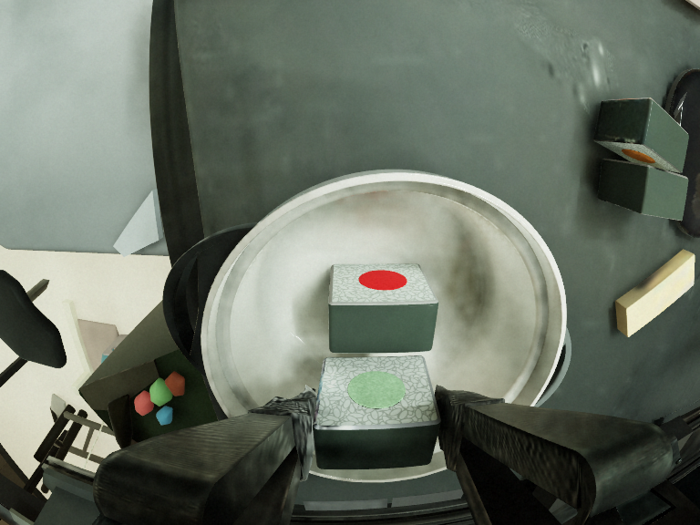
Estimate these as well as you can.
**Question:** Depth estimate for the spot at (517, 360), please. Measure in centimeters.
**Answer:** 11.3

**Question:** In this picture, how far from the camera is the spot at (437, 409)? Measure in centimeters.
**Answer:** 9.1

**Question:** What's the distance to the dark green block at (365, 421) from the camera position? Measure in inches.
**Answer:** 3.5

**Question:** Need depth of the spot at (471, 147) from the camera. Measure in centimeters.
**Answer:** 12.9

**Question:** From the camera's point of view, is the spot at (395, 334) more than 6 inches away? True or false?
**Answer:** False.

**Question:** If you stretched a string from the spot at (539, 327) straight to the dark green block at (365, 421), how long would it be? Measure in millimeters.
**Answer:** 66

